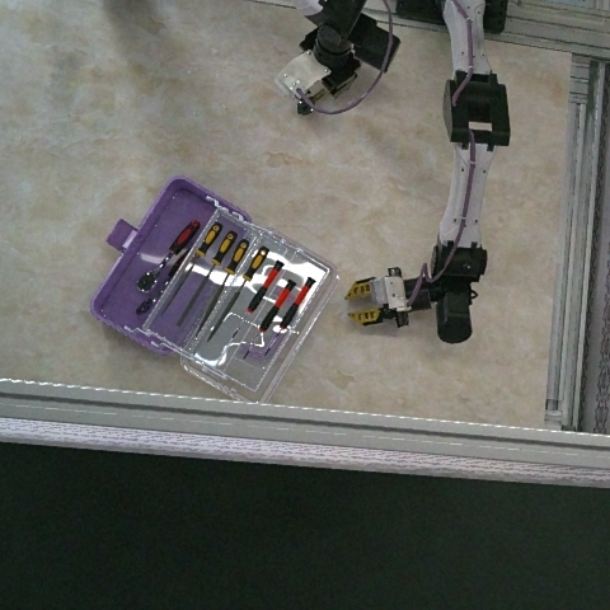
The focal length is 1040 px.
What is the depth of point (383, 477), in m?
2.559
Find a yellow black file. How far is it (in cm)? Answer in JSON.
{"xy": [258, 261], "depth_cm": 165.5}
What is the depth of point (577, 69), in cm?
194.7
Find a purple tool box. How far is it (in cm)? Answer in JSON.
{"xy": [249, 383], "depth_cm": 164.9}
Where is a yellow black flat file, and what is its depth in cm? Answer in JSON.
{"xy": [228, 245], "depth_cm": 168.5}
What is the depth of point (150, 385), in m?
1.727
